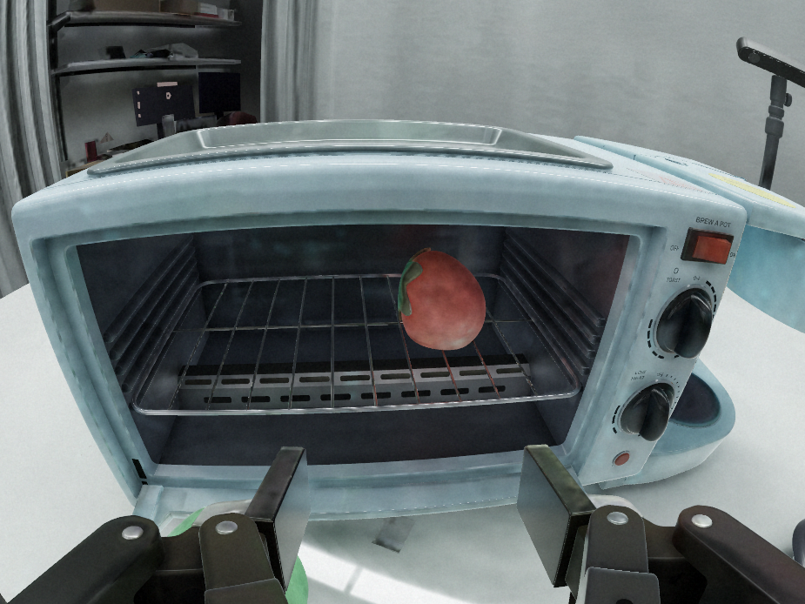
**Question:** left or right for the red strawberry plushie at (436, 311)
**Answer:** Right.

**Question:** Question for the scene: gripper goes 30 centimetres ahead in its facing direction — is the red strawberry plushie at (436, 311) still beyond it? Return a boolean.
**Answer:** False

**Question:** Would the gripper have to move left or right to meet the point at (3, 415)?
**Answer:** Left.

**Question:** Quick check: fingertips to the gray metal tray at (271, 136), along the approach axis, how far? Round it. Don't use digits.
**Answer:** Sixteen centimetres.

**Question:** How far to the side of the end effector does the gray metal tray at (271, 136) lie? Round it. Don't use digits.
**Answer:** Left by nine centimetres.

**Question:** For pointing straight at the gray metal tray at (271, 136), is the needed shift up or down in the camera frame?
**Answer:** Up.

